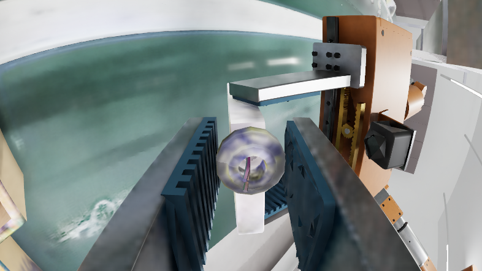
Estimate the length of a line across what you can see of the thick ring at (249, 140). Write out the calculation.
Physical size: about 2.1 cm
Edge pixels: (216, 156), (285, 164)
Apparent size = sqrt((285 - 216)^2 + (164 - 156)^2) = 69 px
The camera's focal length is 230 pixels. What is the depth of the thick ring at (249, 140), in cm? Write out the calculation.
Distance from the camera = focal length * physical size / apparent size = 230 * 2.1 / 69 = 7.0 cm
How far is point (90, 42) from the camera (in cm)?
13.0
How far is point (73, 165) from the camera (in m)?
0.144
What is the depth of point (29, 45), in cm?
9.2
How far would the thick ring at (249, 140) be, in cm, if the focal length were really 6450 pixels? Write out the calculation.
Distance from the camera = focal length * physical size / apparent size = 6450 * 2.1 / 69 = 196.3 cm
